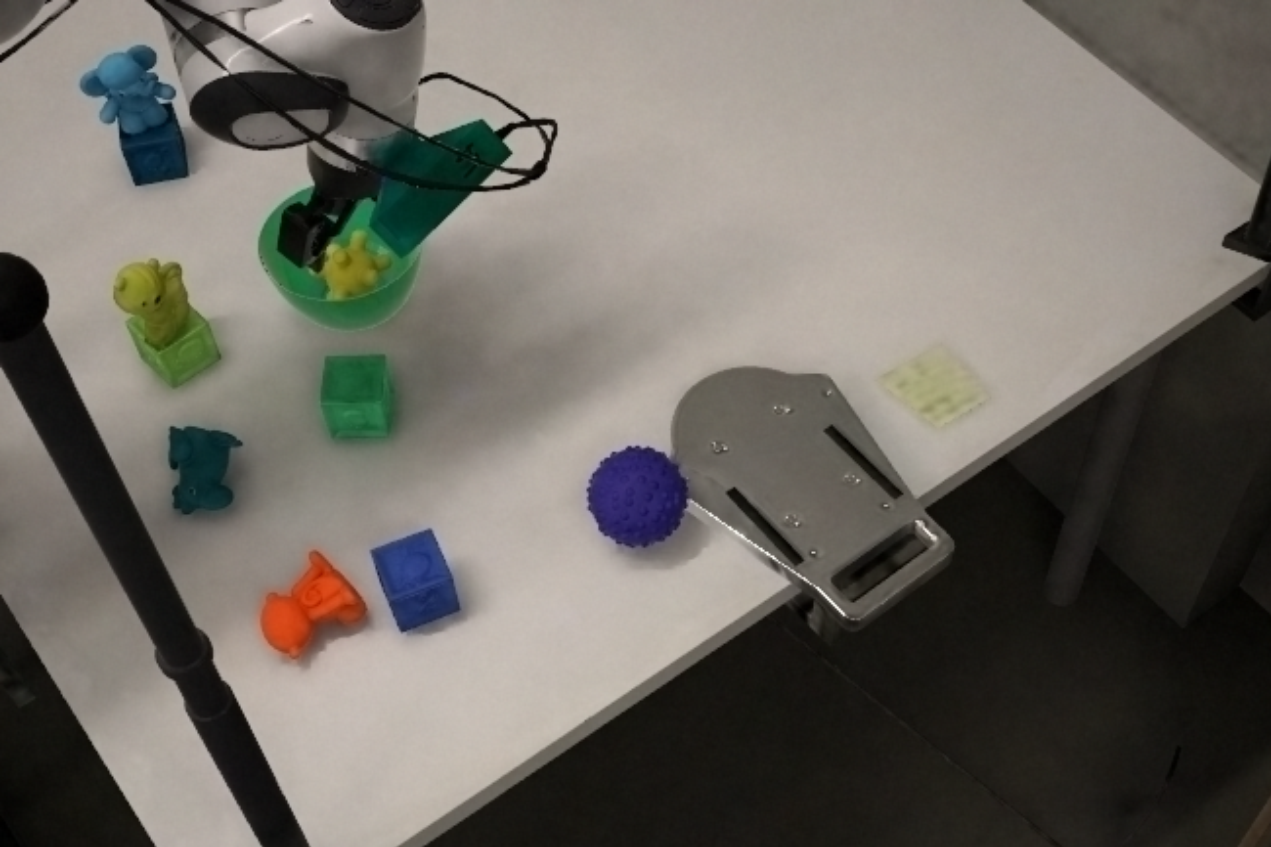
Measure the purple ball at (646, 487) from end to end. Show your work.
Physical size: about 8.3 cm
Edges: (602, 532), (672, 461)
Size in pixels = sqrt((672 - 602)^2 + (532 - 461)^2) = 100 px
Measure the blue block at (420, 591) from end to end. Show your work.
Physical size: about 7.5 cm
Edges: (400, 538), (432, 621)
Size in pixels = sqrt((432 - 400)^2 + (621 - 538)^2) = 89 px
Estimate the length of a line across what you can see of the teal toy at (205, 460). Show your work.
Physical size: about 6.8 cm
Edges: (205, 428), (205, 508)
Size in pixels = 508 - 428 = 80 px
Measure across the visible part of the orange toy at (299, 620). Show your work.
Physical size: about 7.9 cm
Edges: (273, 647), (343, 577)
Size in pixels = sqrt((343 - 273)^2 + (647 - 577)^2) = 99 px
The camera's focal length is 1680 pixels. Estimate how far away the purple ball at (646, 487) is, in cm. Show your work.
Distance from the camera = focal length * physical size / size in pixels = 1680 * 8.3 / 100 = 139.4 cm
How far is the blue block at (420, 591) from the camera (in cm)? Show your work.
Distance from the camera = focal length * physical size / size in pixels = 1680 * 7.5 / 89 = 141.6 cm
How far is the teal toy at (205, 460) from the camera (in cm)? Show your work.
Distance from the camera = focal length * physical size / size in pixels = 1680 * 6.8 / 80 = 142.8 cm
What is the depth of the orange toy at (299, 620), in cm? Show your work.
Distance from the camera = focal length * physical size / size in pixels = 1680 * 7.9 / 99 = 134.1 cm
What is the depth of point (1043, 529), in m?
2.358
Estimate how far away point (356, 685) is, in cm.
136.9
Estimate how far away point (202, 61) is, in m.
1.172
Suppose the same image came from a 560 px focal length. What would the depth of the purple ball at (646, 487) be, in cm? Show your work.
Distance from the camera = focal length * physical size / size in pixels = 560 * 8.3 / 100 = 46.5 cm
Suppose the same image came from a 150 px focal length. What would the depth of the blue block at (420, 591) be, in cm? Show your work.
Distance from the camera = focal length * physical size / size in pixels = 150 * 7.5 / 89 = 12.6 cm
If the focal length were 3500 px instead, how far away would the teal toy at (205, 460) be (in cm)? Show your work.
Distance from the camera = focal length * physical size / size in pixels = 3500 * 6.8 / 80 = 297.5 cm
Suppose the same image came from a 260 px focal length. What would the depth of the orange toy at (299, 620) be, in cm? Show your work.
Distance from the camera = focal length * physical size / size in pixels = 260 * 7.9 / 99 = 20.7 cm
